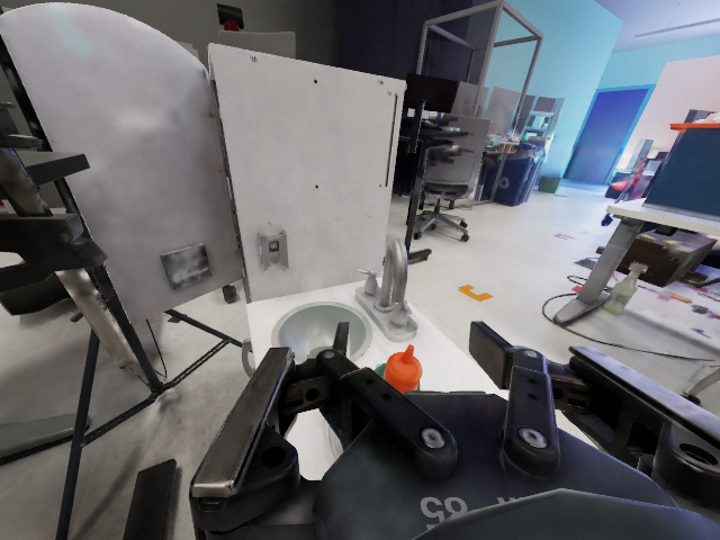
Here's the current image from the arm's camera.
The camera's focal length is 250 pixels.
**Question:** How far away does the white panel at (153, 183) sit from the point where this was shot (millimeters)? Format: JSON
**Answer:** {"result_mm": 480}

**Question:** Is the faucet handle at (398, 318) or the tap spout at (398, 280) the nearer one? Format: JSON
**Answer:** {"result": "tap spout"}

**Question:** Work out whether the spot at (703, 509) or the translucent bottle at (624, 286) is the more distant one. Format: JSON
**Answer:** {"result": "translucent bottle at (624, 286)"}

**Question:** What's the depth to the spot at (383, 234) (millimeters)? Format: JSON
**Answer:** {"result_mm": 553}

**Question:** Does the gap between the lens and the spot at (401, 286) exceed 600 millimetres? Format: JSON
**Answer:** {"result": false}

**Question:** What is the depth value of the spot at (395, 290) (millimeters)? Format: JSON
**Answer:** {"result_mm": 353}

